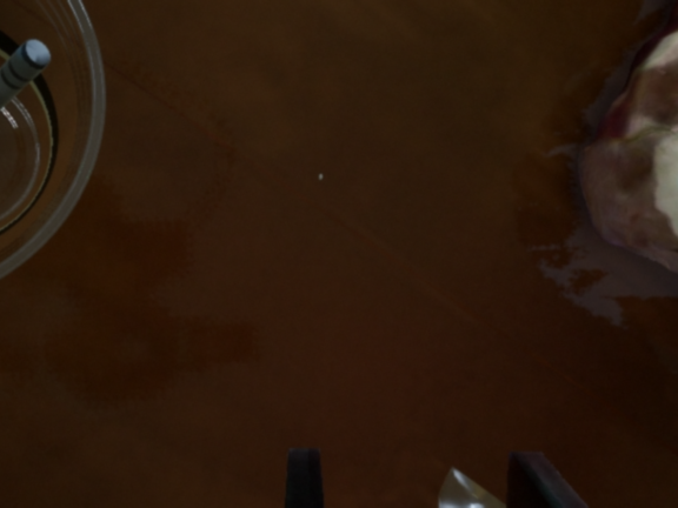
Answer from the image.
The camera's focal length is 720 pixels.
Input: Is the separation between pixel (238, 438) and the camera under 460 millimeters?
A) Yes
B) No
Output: A
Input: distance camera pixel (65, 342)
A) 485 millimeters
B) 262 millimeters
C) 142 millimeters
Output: B
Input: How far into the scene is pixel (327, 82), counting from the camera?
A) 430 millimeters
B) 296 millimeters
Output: B
